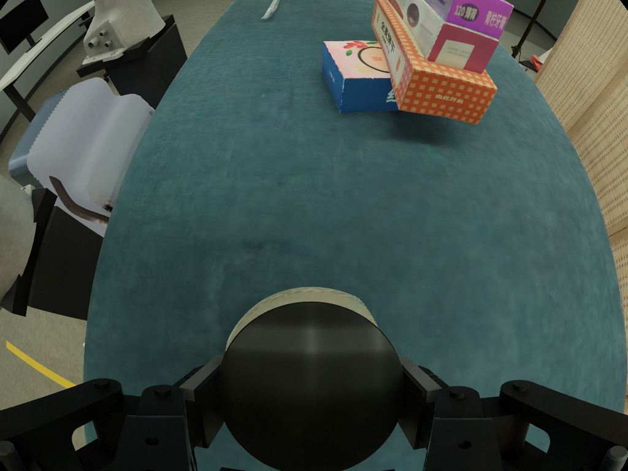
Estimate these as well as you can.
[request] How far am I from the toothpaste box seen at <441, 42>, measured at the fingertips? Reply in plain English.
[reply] Something like 255 mm.
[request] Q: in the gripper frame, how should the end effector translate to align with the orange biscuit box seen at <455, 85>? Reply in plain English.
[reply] Go 126 mm to the right and 202 mm up.
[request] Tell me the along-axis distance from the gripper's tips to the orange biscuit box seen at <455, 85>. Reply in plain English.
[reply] About 65 mm, forward only.
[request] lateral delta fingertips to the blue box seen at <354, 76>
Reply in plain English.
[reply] 43 mm to the right to line up with the blue box seen at <354, 76>.
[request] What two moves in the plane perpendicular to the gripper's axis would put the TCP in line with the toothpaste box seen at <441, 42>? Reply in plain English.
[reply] To center the toothpaste box seen at <441, 42> on the tool axis, the gripper moves 107 mm to the right and 227 mm up.
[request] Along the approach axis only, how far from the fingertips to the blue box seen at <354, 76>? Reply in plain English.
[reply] The blue box seen at <354, 76> is 113 mm ahead.
